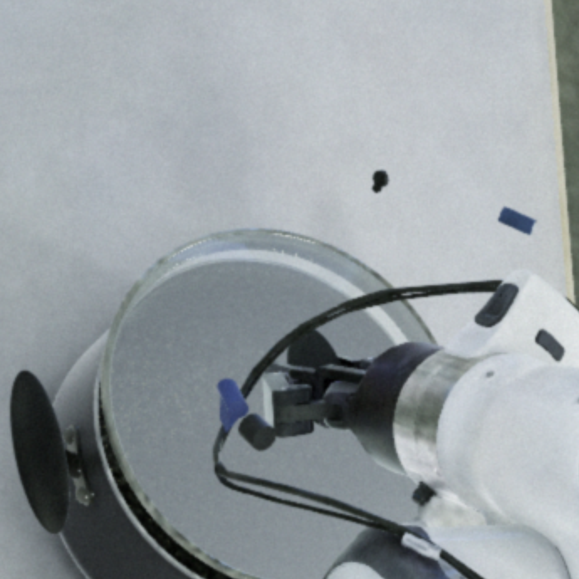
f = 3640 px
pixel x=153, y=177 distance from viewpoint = 2.4 m.
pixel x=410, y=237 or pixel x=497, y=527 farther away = Pixel x=410, y=237.
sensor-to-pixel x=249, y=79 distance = 2.4 m.
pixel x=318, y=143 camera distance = 2.4 m.
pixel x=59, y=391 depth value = 2.3 m.
